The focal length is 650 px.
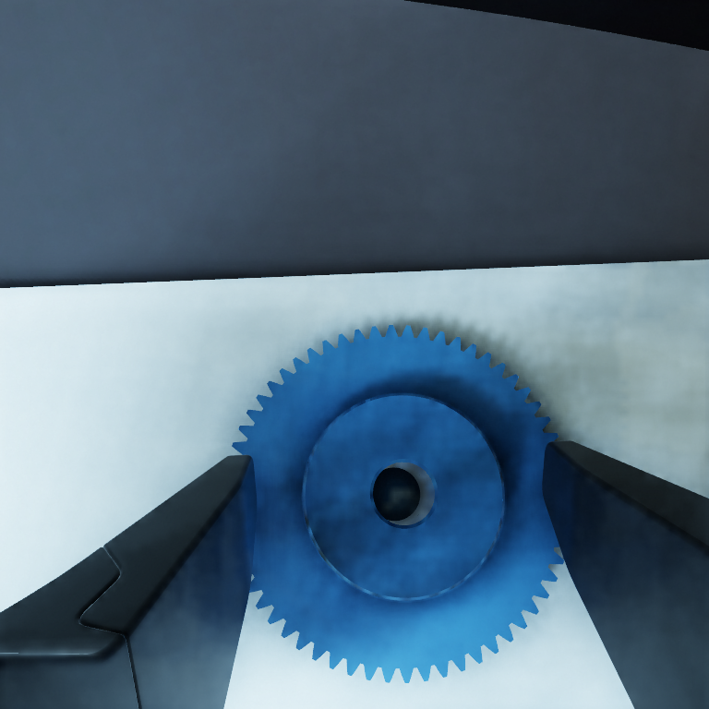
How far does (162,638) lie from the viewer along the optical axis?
0.064 meters

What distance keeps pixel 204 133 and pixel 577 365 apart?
0.320 feet

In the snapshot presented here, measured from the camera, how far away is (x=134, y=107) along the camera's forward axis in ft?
0.493

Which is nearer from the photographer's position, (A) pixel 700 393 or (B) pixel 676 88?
(A) pixel 700 393

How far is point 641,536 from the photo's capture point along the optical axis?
0.259 ft

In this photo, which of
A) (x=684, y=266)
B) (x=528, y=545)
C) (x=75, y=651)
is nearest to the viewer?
(x=75, y=651)

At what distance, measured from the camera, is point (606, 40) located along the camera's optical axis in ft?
0.514

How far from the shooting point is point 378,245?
0.144 meters

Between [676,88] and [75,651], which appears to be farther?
[676,88]

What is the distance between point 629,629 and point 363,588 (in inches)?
1.54

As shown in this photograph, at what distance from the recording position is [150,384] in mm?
130

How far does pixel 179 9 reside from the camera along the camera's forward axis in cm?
15.6

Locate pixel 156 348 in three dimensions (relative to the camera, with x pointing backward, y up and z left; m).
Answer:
(-0.131, 0.001, 0.040)

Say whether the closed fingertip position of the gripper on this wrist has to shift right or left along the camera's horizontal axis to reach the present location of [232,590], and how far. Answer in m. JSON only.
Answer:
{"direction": "left", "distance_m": 0.024}

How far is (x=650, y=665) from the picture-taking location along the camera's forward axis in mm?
79

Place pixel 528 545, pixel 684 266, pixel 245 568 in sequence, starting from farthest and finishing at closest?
pixel 684 266, pixel 528 545, pixel 245 568

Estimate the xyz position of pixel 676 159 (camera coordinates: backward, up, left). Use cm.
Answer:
(-15.0, 4.5, -7.5)

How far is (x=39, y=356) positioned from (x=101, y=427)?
0.064 ft

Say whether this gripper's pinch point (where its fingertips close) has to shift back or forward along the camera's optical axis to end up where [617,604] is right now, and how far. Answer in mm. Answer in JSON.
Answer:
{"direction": "back", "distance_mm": 24}

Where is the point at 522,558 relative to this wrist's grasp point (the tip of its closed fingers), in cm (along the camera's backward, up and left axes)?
(-0.5, -1.5, -2.2)

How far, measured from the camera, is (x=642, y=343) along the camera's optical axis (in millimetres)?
133

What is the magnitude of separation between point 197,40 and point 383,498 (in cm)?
11.5

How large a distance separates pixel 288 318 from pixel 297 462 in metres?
0.032

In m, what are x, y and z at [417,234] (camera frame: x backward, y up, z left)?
(-0.145, 0.027, -0.014)

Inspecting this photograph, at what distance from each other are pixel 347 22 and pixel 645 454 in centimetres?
11.9

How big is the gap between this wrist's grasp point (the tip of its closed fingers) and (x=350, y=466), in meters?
0.009

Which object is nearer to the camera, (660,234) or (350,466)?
(350,466)
